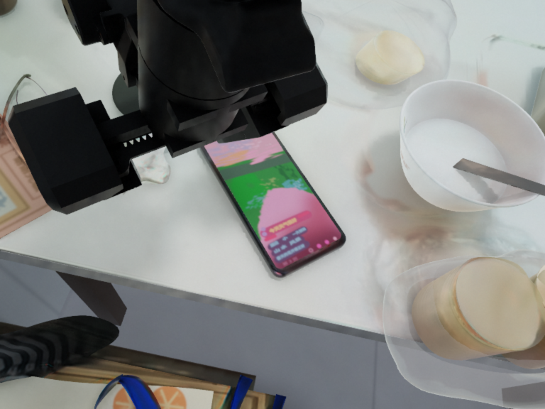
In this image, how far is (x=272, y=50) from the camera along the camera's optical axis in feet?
0.445

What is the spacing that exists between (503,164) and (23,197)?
0.462 metres

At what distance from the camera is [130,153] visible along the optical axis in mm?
240

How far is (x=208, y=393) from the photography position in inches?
18.40

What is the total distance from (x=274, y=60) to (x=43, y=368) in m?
0.454

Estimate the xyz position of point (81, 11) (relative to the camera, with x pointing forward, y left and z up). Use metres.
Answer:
(0.212, 0.097, 0.098)

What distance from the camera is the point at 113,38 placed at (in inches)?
8.71

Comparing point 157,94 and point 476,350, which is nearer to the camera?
point 157,94

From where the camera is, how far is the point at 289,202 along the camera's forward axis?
0.399 metres

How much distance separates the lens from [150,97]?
0.672ft

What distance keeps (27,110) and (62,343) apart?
14.13 inches

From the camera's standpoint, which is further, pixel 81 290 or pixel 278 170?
pixel 81 290

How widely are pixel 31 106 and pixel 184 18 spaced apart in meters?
0.129

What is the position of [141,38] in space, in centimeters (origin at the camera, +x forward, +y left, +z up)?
(17.0, 5.4, 6.8)

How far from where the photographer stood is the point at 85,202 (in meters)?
0.230

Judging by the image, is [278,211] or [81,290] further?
[81,290]

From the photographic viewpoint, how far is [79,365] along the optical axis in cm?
47.9

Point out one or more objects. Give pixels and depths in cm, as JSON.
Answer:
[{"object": "phone", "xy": [302, 217], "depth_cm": 39.3}, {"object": "metal spatula", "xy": [516, 180], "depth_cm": 37.6}]
